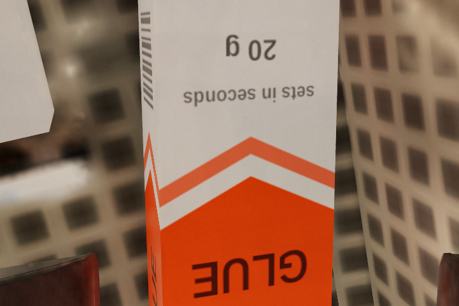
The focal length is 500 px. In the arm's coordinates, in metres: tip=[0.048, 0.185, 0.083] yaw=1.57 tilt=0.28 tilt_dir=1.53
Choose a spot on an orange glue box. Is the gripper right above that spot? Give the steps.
Orange glue box: at (214, 64)
Where the gripper would land: (220, 231)
Offset right in the image ≈ -0.001 m
Offset up in the image ≈ 0.033 m
Image right, in the arm's axes = (cos(yaw), sin(yaw)) = (cos(1.57), sin(1.57)) = (0.001, 1.000)
Image up, in the arm's axes = (-sin(yaw), cos(yaw)) = (-1.000, 0.001)
Move = offset right × image right + offset up × image up = -0.001 × (0.001, 1.000) + 0.033 × (-1.000, 0.001) = (-0.033, -0.001) m
New position = tip + move = (0.048, 0.185) + (-0.033, -0.001) = (0.015, 0.184) m
Length of the move = √((-0.033)² + (-0.001)²) = 0.033 m
Lined up (within 0.02 m)? 0.033 ≥ 0.02, so no
